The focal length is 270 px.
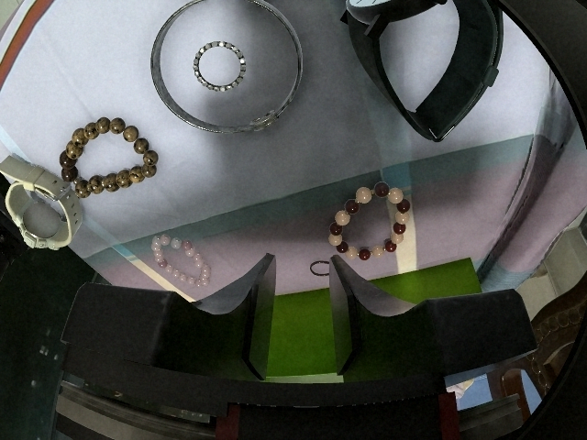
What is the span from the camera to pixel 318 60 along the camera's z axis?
88 millimetres

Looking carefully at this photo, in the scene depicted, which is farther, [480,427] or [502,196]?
[502,196]

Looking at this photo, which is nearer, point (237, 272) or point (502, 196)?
point (502, 196)

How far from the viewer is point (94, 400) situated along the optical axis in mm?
29

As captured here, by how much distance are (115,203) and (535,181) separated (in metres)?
0.256

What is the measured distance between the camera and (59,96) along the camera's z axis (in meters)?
0.089

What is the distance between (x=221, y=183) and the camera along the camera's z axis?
137 mm

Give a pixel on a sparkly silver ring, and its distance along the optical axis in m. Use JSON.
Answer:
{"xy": [242, 75], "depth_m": 0.091}

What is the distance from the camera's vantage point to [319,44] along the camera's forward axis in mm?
83

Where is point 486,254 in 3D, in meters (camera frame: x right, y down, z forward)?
(0.161, 0.029, 0.185)

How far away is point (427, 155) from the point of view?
0.119 meters

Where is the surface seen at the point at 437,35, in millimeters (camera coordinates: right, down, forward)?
(54, -69, 75)

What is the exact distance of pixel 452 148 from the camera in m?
0.115

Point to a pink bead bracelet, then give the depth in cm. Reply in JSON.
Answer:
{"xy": [177, 245], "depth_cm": 17.1}

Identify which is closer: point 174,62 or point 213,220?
point 174,62

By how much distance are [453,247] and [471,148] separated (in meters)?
0.092

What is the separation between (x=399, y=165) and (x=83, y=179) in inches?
7.21

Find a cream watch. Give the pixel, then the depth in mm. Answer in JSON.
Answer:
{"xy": [32, 223], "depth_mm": 132}

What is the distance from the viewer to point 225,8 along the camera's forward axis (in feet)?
0.236

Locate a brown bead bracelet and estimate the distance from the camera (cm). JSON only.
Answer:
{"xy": [87, 186], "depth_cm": 13.0}

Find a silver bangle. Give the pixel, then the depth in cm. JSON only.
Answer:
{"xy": [175, 109], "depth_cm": 9.9}

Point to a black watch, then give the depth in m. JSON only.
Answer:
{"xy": [483, 18], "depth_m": 0.055}

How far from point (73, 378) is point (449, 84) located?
879 mm
